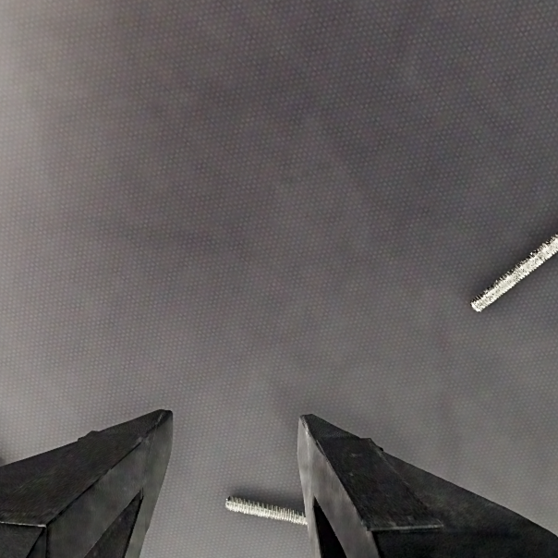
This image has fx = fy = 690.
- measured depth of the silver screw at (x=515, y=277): 179 millimeters
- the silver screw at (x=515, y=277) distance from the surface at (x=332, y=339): 51 millimeters
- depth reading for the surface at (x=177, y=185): 176 millimeters
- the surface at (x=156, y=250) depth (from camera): 182 millimeters
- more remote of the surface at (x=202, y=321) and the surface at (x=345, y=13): the surface at (x=202, y=321)
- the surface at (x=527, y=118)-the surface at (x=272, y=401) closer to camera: the surface at (x=527, y=118)
